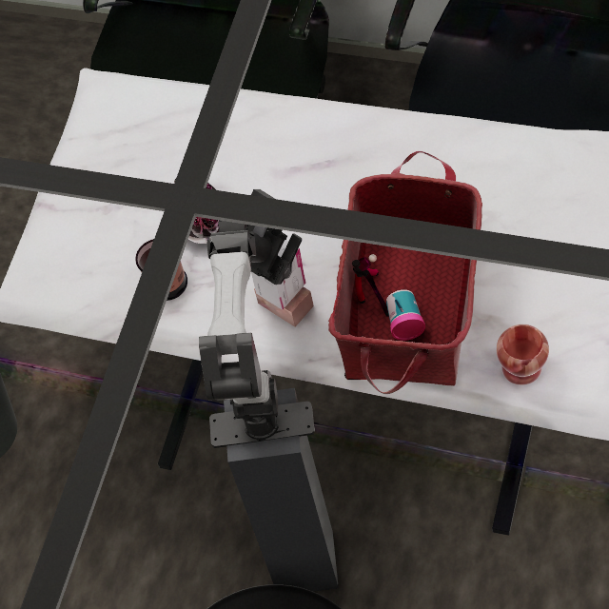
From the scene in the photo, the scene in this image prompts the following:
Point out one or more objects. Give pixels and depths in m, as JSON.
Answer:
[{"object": "small tripod", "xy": [363, 270], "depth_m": 3.088}]

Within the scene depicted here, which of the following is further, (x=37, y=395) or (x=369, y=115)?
(x=37, y=395)

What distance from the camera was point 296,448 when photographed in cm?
303.0

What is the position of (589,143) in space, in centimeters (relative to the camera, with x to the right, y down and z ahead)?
(59.2, -33.5, 331.0)

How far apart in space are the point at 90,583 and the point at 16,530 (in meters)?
0.24

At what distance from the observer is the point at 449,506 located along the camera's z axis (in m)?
3.71

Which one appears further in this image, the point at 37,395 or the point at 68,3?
the point at 68,3

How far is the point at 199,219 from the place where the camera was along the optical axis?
325.9 cm

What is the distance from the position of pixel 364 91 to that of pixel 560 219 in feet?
4.15

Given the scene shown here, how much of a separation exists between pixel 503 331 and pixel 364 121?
649 mm

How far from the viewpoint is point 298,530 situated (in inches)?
131.37

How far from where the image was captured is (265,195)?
2929 mm

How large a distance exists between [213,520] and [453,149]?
3.518ft

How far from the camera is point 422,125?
133.28 inches

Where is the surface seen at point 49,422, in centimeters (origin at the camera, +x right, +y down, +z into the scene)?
(-63.1, 29.1, 395.0)

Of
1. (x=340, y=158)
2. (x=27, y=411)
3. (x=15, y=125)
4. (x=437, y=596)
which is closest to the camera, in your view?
(x=340, y=158)

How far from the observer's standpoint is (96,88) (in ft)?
11.63

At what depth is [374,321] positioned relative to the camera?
10.330 feet
